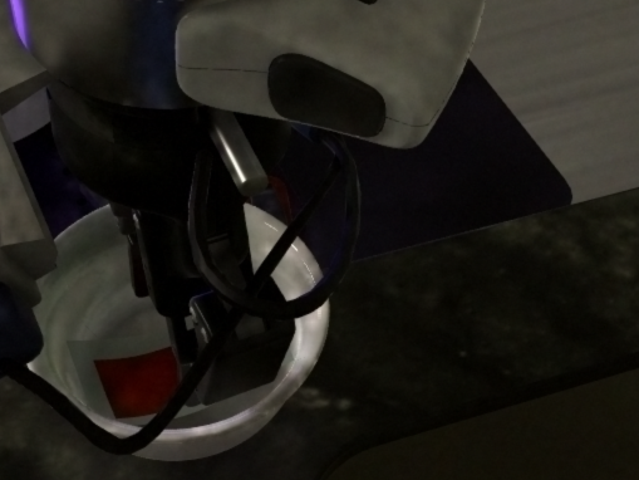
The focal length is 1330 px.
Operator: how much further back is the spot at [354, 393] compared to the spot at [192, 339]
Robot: I'd say 3.3 in.
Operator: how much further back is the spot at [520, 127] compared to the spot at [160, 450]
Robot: I'd say 12.6 in.
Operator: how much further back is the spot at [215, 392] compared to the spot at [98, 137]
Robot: I'd say 2.4 in.
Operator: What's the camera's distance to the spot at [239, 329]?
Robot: It's about 16.0 in away.
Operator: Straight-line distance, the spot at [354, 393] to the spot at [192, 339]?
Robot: About 4.2 in.
